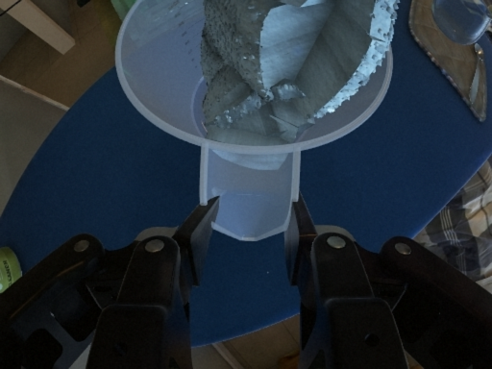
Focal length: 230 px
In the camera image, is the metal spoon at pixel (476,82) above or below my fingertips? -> above
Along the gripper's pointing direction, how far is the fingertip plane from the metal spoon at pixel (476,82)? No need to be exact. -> roughly 0.16 m
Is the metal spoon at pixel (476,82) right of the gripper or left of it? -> right
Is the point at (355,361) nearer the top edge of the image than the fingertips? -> no
